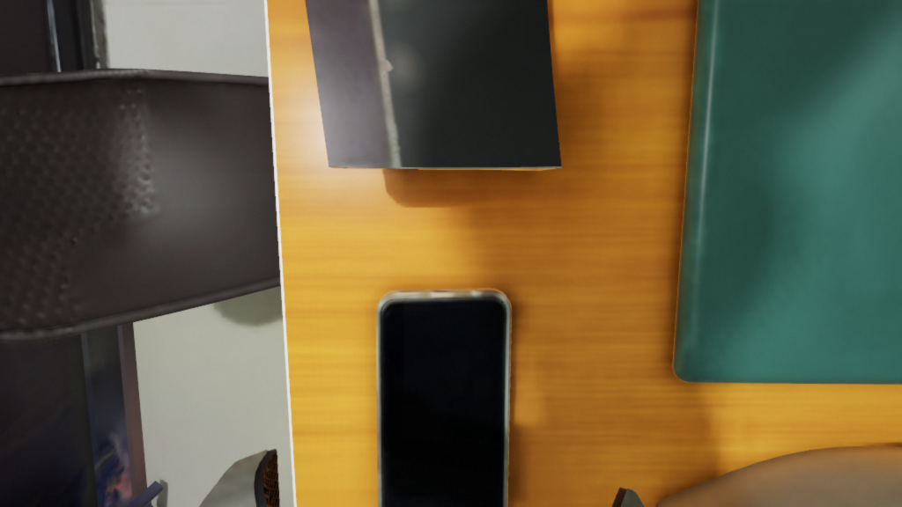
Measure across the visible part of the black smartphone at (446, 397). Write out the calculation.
True size ≈ 7.7 cm
Opposite edges: (377, 397), (510, 397)
Apparent size = 510 − 377 = 133 px
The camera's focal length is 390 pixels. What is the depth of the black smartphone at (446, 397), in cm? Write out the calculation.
Distance = focal length × true size ÷ apparent size = 390 × 7.7 ÷ 133 = 22.6 cm
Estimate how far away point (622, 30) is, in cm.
22.1
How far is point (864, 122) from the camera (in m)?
0.210
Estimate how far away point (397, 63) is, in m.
0.157
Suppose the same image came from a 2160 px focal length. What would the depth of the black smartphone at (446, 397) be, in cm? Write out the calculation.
Distance = focal length × true size ÷ apparent size = 2160 × 7.7 ÷ 133 = 125.1 cm
